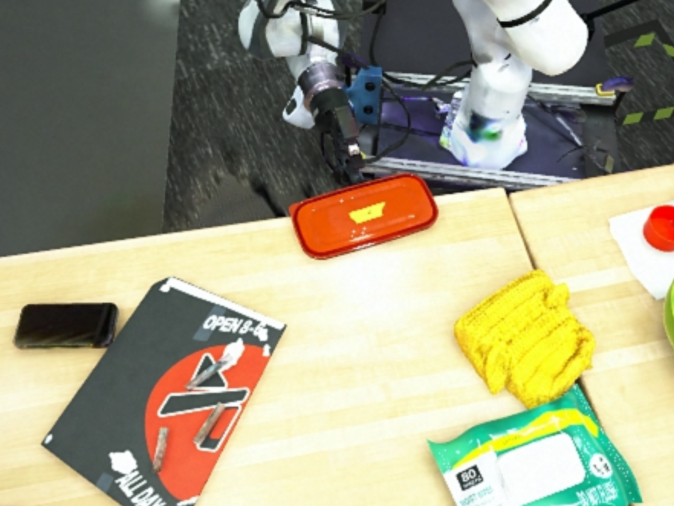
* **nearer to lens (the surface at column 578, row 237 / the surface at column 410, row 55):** The surface at column 578, row 237
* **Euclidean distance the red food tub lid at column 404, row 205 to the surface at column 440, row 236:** 0.080 m
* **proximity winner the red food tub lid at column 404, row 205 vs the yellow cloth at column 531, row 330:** The yellow cloth
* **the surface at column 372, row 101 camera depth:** 1.158 m
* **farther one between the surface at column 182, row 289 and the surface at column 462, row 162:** The surface at column 462, row 162
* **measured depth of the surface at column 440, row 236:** 1.008 m
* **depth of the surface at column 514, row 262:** 0.980 m
